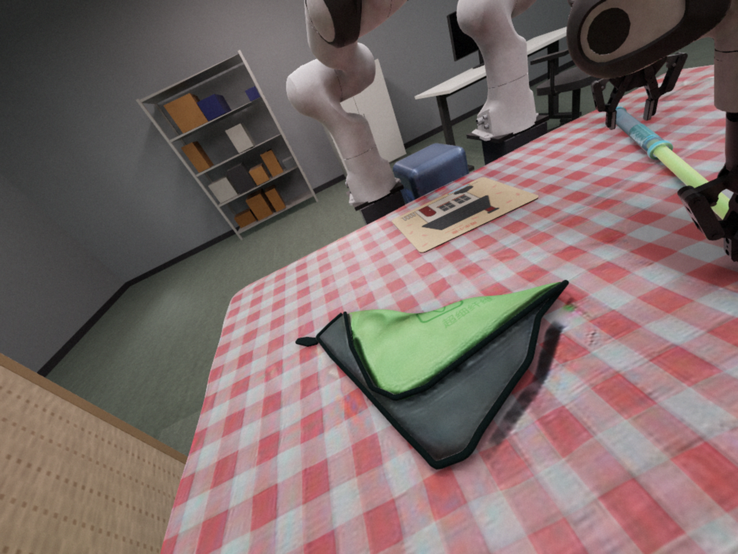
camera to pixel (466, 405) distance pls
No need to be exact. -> ~11 inches
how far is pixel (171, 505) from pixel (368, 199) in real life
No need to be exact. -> ~38 inches
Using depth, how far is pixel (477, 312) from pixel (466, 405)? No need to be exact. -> ~5 inches
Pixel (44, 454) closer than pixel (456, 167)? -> Yes
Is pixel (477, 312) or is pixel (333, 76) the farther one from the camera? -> Pixel (333, 76)
